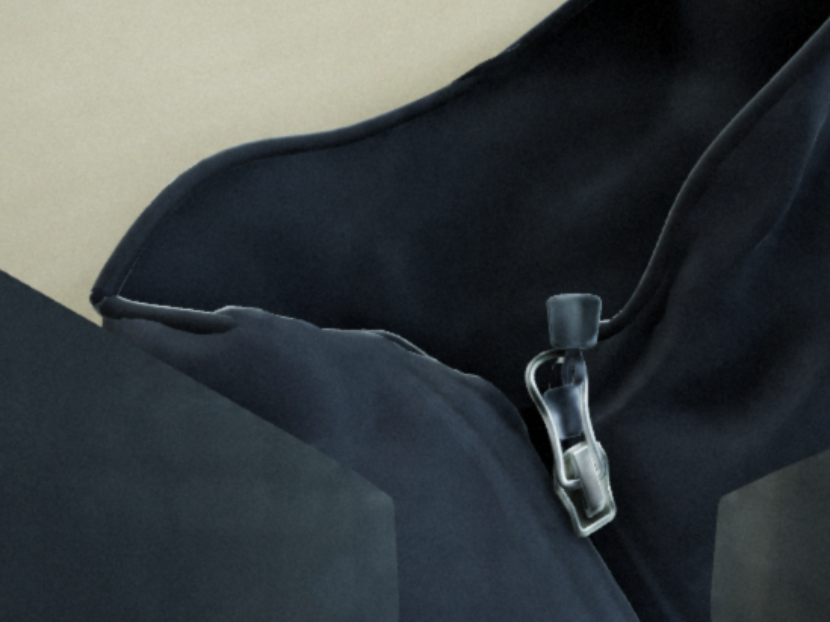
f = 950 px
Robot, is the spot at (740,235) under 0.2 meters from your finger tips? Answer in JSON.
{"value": true}
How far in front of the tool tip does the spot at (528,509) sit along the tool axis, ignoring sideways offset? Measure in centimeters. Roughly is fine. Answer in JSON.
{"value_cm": 6}
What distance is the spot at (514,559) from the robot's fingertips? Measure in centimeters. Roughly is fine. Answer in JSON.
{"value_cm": 7}
